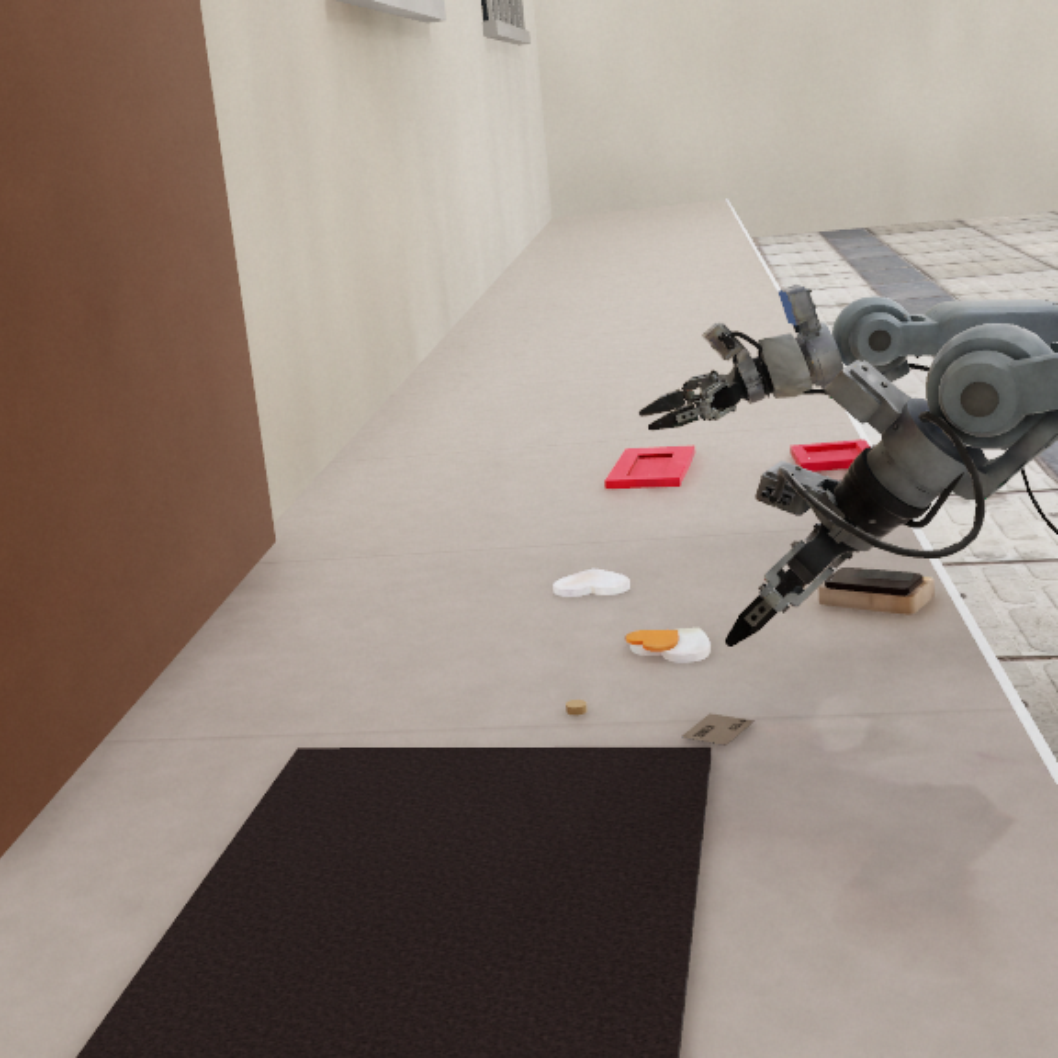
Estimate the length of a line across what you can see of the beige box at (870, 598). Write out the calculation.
True span ~ 11.9 cm
Opposite edges: (819, 601), (934, 595)
Span in the image = sqrt((934 - 819)**2 + (601 - 595)**2) = 115 px
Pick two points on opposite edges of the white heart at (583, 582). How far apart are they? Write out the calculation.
True span ~ 9.0 cm
Opposite edges: (553, 584), (629, 580)
Span in the image = sqrt((629 - 553)**2 + (584 - 580)**2) = 76 px
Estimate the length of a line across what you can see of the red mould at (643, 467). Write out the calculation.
True span ~ 11.7 cm
Opposite edges: (611, 469), (690, 465)
Span in the image = sqrt((690 - 611)**2 + (469 - 465)**2) = 79 px
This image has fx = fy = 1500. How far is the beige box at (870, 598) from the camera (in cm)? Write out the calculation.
Distance from the camera = focal length * true span / span in the image = 1500 * 11.9 / 115 = 155.2 cm
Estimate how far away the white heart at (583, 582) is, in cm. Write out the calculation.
Distance from the camera = focal length * true span / span in the image = 1500 * 9.0 / 76 = 177.6 cm
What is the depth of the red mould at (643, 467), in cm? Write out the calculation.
Distance from the camera = focal length * true span / span in the image = 1500 * 11.7 / 79 = 222.2 cm
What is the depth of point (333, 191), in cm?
280.9
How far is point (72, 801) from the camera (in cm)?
138.3
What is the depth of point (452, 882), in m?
1.135
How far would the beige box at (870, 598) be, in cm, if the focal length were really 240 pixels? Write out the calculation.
Distance from the camera = focal length * true span / span in the image = 240 * 11.9 / 115 = 24.8 cm
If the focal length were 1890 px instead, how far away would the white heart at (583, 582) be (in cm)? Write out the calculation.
Distance from the camera = focal length * true span / span in the image = 1890 * 9.0 / 76 = 223.8 cm
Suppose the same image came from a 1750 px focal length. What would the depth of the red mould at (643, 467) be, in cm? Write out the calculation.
Distance from the camera = focal length * true span / span in the image = 1750 * 11.7 / 79 = 259.2 cm
